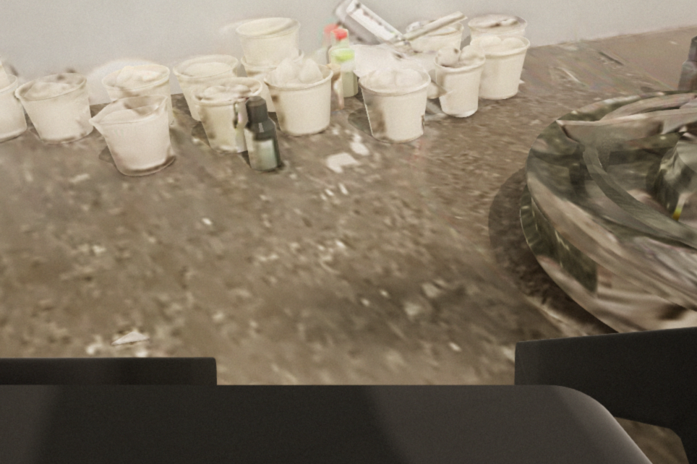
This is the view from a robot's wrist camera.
What's the straight-line gap from fingertip to the point at <398, 83> (mm)? approx. 394mm
Tell me the distance between the camera and the point at <414, 134>. (Unit: mm) approx. 509mm
how far do my fingers have to go to hit the point at <144, 160>, each way
(Unit: mm) left 177mm, up 22mm, forward 366mm
Sideways, where's the point at <414, 134> compared to the fingertips (mm)? right 38mm
